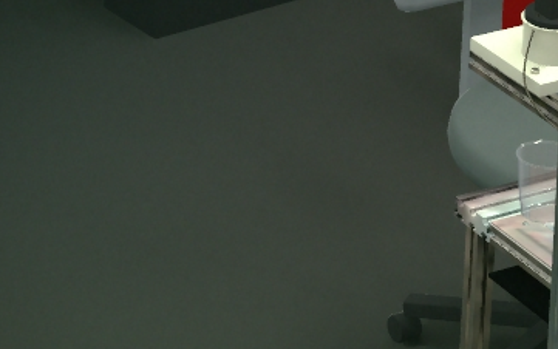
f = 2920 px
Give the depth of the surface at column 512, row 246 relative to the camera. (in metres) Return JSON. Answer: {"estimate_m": 3.86}
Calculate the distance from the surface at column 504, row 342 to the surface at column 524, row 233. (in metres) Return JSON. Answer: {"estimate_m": 1.27}
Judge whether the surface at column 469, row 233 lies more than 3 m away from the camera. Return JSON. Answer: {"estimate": true}
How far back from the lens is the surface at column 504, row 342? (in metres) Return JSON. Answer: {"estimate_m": 5.12}
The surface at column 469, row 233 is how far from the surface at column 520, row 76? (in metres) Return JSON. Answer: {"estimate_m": 0.35}
